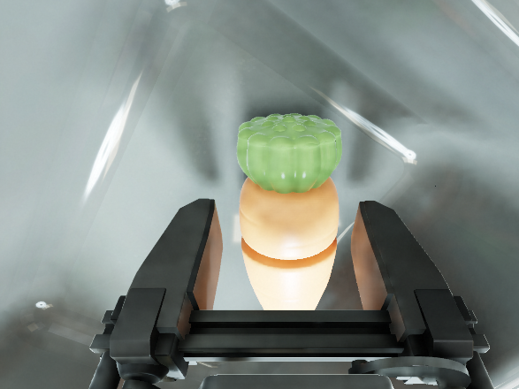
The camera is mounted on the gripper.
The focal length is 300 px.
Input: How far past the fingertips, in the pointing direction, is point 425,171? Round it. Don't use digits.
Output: two centimetres
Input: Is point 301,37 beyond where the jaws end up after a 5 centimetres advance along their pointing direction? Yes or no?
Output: no
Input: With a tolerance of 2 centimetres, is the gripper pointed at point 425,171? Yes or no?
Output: no
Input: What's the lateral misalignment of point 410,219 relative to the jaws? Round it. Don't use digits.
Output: right five centimetres
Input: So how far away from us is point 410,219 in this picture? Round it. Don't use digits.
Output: thirteen centimetres
